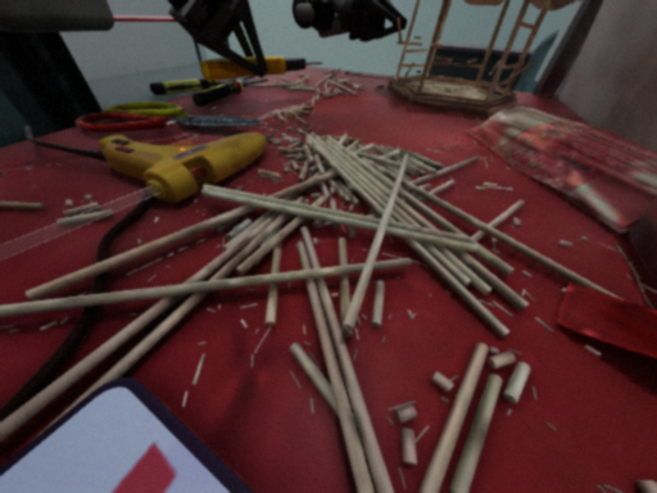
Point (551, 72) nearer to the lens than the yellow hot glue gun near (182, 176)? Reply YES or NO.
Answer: NO.
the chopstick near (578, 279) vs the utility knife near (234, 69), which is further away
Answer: The utility knife.
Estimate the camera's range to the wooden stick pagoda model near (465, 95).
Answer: 449 mm.
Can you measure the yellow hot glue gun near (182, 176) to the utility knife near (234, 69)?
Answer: 238 mm.
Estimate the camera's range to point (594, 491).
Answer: 77 mm.
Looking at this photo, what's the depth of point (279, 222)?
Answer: 153 mm.
